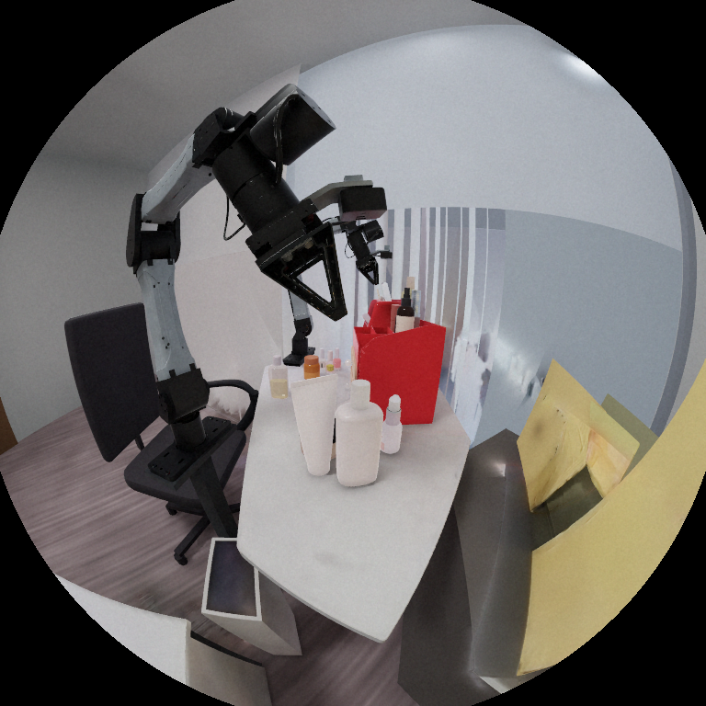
**Question:** What's the distance to the white bottle at 350,457 from the camera position (inches)? Reply in plain English.
**Answer:** It's 13.4 inches away.

**Question:** Quick one: is the white bottle at 350,457 under 5 inches wide?
**Answer:** Yes

**Question:** Looking at this photo, what's the depth of the white squeeze tube at 318,421 (inches)? Reply in plain English.
**Answer:** Maybe 14.1 inches.

**Question:** Work out how far the tall whitish box at 242,606 is from the white bottle at 350,457. Give it in inches. Reply in plain English.
**Answer:** About 13.2 inches.

